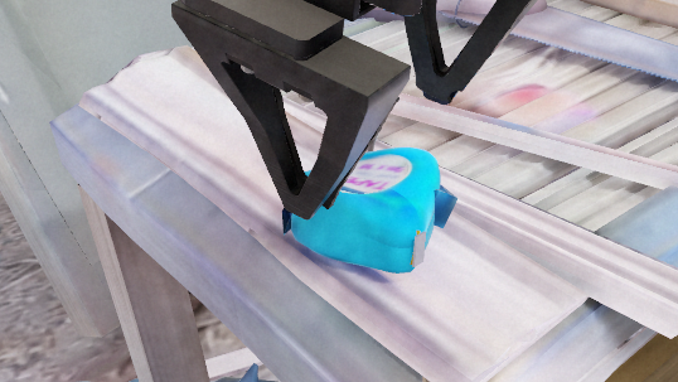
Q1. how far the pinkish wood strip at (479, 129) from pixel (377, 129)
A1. That's roughly 19.3 centimetres.

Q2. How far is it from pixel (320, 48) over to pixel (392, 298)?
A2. roughly 11.8 centimetres

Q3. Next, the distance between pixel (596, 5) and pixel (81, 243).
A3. About 51.0 centimetres.

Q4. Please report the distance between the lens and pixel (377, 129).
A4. It's about 24.1 centimetres away.

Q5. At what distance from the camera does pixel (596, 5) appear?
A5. Pixel (596, 5) sits about 58.7 centimetres away.

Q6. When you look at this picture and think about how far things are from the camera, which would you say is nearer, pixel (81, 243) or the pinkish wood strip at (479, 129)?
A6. Looks like the pinkish wood strip at (479, 129).

